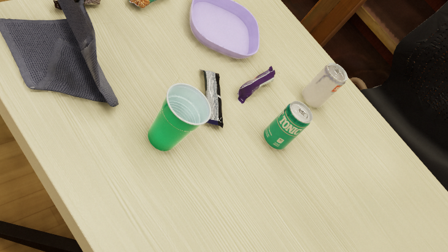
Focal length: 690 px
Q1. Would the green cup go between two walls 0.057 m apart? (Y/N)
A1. N

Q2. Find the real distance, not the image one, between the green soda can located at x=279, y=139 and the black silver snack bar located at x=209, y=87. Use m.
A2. Roughly 0.18 m

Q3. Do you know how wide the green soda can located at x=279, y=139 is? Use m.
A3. Roughly 0.06 m

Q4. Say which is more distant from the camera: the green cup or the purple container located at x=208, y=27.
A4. The purple container

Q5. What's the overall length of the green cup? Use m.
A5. Roughly 0.13 m

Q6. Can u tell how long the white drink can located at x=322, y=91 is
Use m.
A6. Roughly 0.11 m

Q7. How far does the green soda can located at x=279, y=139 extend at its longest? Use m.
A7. Roughly 0.11 m

